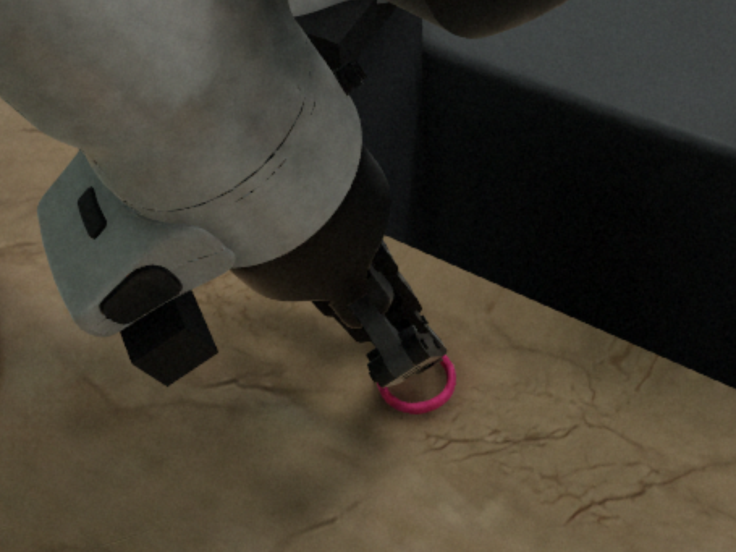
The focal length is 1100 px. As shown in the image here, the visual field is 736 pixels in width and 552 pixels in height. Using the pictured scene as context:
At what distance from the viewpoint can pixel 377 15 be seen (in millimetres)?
718

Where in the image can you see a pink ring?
(448, 368)

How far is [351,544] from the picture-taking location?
521mm

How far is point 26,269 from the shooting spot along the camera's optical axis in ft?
2.072

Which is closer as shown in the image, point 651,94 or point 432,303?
point 432,303

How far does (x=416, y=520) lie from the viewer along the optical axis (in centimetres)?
52.6

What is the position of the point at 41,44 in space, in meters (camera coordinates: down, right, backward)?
(-0.062, -0.087, -0.294)

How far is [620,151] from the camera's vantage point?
0.816m

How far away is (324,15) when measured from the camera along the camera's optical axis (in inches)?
27.55

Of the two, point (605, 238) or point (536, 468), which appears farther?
point (605, 238)

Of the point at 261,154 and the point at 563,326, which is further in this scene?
the point at 563,326

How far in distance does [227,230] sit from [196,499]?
0.680ft

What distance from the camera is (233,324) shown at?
59.9 centimetres

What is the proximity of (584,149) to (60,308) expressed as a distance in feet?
1.367

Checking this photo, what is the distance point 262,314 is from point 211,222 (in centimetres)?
23.0

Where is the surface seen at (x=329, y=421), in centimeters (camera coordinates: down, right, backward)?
(7.5, -2.0, -56.1)

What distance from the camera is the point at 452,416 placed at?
0.557 metres

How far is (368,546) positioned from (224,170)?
0.774 feet
